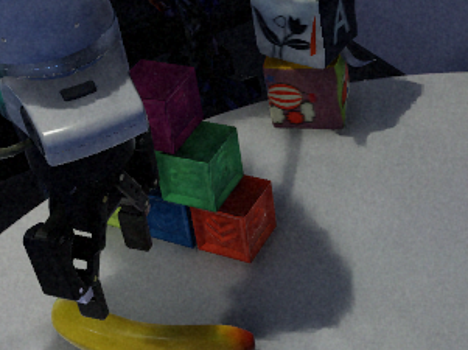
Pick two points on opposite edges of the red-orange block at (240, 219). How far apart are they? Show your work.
Physical size ≈ 7.7 cm
Edge pixels: (192, 225), (275, 215)
Size in the image = sqrt((275 - 192)^2 + (225 - 215)^2) = 84 px
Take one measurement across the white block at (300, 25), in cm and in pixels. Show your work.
Physical size ≈ 10.2 cm
Edge pixels: (253, 32), (355, 19)
Size in the image = sqrt((355 - 253)^2 + (32 - 19)^2) = 103 px
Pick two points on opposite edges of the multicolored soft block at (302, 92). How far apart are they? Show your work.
Physical size ≈ 8.4 cm
Edge pixels: (267, 93), (349, 91)
Size in the image = sqrt((349 - 267)^2 + (93 - 91)^2) = 82 px
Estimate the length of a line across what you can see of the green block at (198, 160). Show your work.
Physical size ≈ 7.1 cm
Edge pixels: (195, 129), (205, 209)
Size in the image = sqrt((205 - 195)^2 + (209 - 129)^2) = 81 px
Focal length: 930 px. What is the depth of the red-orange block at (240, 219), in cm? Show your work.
Distance from the camera = focal length * physical size / size in the image = 930 * 7.7 / 84 = 85.2 cm
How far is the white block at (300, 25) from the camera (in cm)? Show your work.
Distance from the camera = focal length * physical size / size in the image = 930 * 10.2 / 103 = 92.1 cm
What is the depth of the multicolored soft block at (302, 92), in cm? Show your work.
Distance from the camera = focal length * physical size / size in the image = 930 * 8.4 / 82 = 95.3 cm
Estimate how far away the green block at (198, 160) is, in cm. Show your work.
Distance from the camera = focal length * physical size / size in the image = 930 * 7.1 / 81 = 81.5 cm
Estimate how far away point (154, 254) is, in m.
0.844
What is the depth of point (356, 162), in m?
0.908
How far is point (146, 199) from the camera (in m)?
0.705
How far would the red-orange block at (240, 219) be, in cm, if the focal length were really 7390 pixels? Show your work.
Distance from the camera = focal length * physical size / size in the image = 7390 * 7.7 / 84 = 677.4 cm
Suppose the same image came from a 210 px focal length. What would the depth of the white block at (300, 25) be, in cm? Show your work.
Distance from the camera = focal length * physical size / size in the image = 210 * 10.2 / 103 = 20.8 cm
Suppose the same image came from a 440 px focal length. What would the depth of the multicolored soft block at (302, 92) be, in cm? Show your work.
Distance from the camera = focal length * physical size / size in the image = 440 * 8.4 / 82 = 45.1 cm
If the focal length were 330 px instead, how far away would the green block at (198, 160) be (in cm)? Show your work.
Distance from the camera = focal length * physical size / size in the image = 330 * 7.1 / 81 = 28.9 cm
